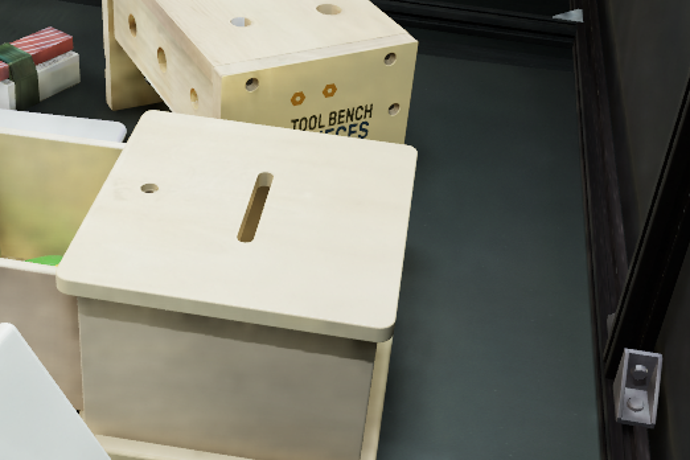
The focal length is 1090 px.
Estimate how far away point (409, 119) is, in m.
0.829
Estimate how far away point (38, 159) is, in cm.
59.8
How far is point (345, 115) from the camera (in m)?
0.652
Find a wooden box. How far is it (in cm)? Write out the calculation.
Position in the image: (266, 361)
Opposite edges: (55, 277), (395, 325)
Size in the image = √((395 − 55)² + (325 − 277)²) = 343 px
Actual size ≈ 14.8 cm
Depth = focal length × actual size ÷ size in the image = 1090 × 14.8 ÷ 343 = 47.0 cm
